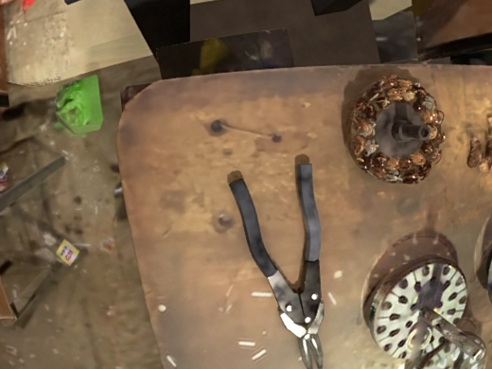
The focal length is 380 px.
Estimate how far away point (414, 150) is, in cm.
41.6
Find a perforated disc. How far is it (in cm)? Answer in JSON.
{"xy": [426, 311], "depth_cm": 43.6}
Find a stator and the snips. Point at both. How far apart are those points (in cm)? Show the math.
Stator: pixel (398, 111), depth: about 40.2 cm
Snips: pixel (310, 308), depth: about 42.6 cm
Difference across the image: about 24.7 cm
Depth difference = 42.6 - 40.2 = 2.4 cm
Straight-line distance = sqrt(difference across the image^2 + depth difference^2) = sqrt(24.7^2 + 2.4^2) = 24.8 cm
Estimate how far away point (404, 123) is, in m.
0.389
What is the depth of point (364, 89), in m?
0.399
